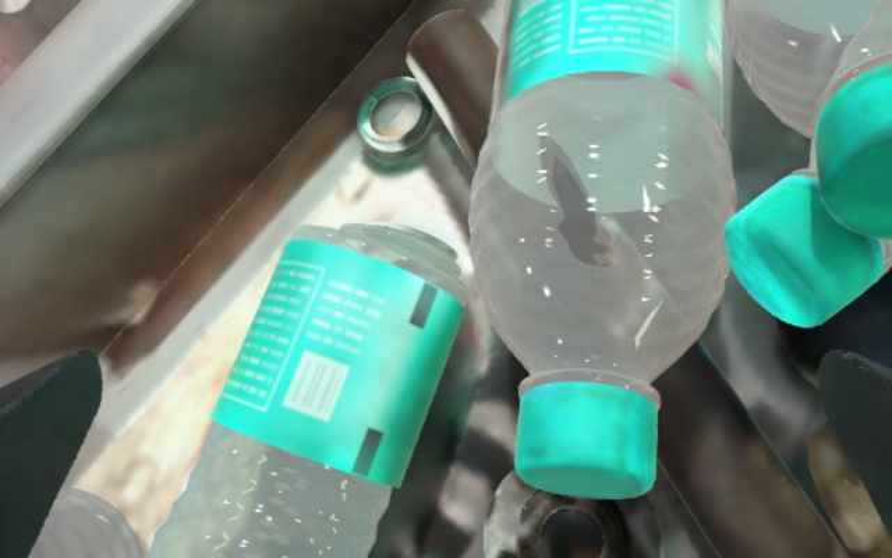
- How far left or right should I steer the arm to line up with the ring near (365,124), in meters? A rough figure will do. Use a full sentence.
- The lateral move that lines the hand up with the ring near (365,124) is 0.03 meters left.
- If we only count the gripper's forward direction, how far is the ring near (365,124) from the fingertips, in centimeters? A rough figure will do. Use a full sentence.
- Only counting the approach direction, the ring near (365,124) is forward of the fingertip plane by 19 centimeters.
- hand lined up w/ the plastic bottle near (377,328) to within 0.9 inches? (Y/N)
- N
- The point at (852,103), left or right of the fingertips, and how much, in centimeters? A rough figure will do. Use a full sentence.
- The off-center distance of the point at (852,103) from the gripper centerline is 7 centimeters right.
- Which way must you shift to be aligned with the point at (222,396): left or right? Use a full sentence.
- Relative to my fingers, the point at (222,396) is on my left.
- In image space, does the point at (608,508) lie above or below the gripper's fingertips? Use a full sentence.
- In the picture, the point at (608,508) is below the gripper's fingertips.
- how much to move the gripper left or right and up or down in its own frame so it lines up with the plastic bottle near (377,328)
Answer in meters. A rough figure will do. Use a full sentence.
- The in-plane displacement from the gripper axis to the plastic bottle near (377,328) amounts to 0.02 meters left and 0.05 meters down.
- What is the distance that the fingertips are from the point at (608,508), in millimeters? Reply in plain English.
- Straight-line range from the fingertips to the point at (608,508): 150 millimeters.
